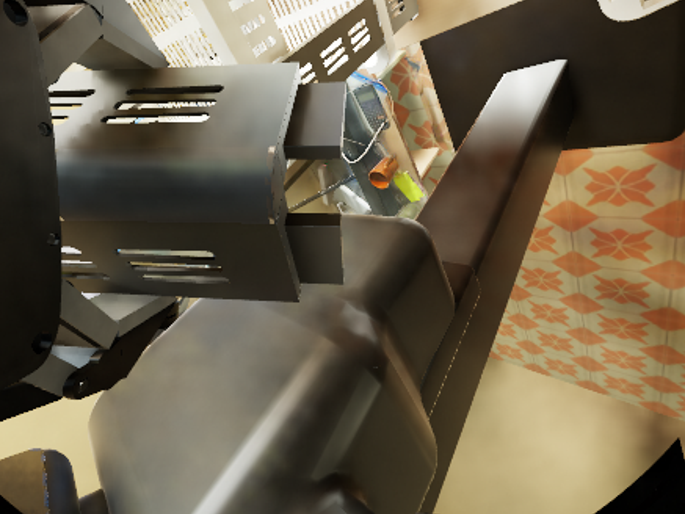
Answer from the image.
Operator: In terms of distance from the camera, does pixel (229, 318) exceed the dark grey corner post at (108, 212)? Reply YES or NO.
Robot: YES
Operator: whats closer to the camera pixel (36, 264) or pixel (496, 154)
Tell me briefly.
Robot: Pixel (36, 264), it seems.
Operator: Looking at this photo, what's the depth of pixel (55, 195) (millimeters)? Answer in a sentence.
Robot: The camera is 68mm from pixel (55, 195).
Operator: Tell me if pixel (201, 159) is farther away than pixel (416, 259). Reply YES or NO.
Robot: NO
